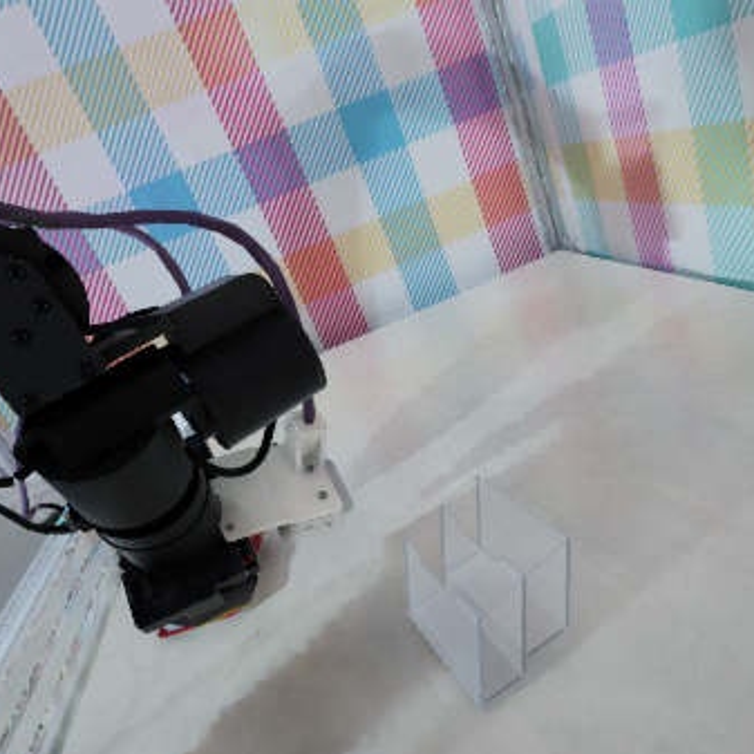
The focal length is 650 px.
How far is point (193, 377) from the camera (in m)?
0.28
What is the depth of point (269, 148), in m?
1.02
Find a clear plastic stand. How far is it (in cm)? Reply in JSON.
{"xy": [479, 625], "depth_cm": 32.1}
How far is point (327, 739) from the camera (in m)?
0.36
